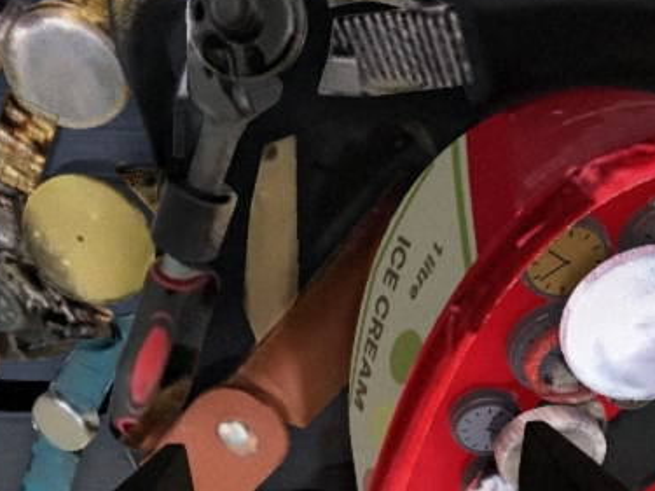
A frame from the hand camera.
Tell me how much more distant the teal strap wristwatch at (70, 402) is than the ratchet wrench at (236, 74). 7.8 centimeters
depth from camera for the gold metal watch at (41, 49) 18.8 centimeters
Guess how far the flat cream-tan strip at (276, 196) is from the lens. 19.9 centimeters
